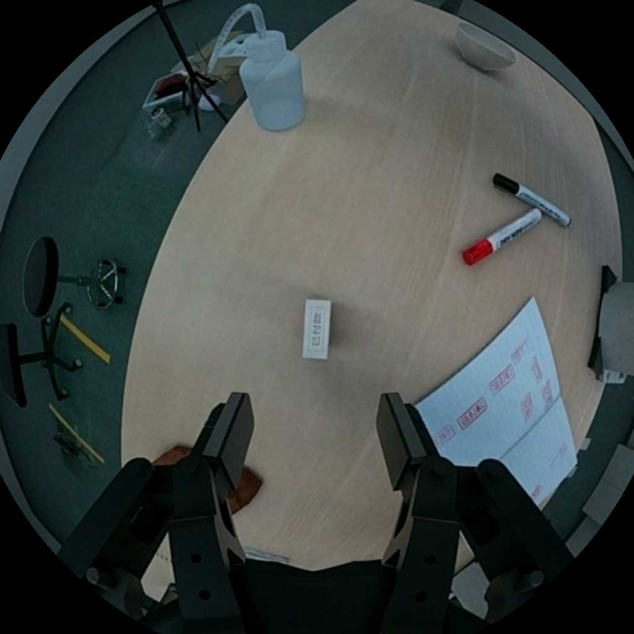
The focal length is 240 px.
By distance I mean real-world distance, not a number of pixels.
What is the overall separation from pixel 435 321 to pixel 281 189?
18.6cm

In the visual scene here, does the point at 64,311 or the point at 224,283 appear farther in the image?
the point at 64,311

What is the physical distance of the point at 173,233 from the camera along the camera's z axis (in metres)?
0.206

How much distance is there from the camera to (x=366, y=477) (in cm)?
20.8

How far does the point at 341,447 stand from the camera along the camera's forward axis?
208 millimetres

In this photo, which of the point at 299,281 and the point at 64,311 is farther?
the point at 64,311

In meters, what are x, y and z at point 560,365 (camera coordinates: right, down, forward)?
(0.318, 0.064, 0.201)

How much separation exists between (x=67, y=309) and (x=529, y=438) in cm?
195.9

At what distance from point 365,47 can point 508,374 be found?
0.477 m

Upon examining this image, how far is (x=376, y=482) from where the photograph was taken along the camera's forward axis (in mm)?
208

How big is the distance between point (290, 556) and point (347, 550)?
78 millimetres

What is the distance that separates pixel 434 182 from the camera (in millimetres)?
199

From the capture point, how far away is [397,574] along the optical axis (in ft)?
0.089

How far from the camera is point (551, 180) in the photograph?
7.62 inches

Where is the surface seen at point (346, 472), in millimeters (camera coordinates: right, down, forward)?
(29, 155, 209)

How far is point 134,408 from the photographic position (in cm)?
21.2

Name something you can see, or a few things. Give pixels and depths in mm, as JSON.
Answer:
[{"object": "small stamp", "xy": [312, 343], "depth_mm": 139}, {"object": "office chair", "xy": [77, 363], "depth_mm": 936}, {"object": "stool", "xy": [41, 300], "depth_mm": 467}, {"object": "white squeeze bottle", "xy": [270, 101], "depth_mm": 153}, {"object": "black-capped marker", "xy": [545, 207], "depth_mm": 183}]

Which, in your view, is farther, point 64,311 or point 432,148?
point 64,311
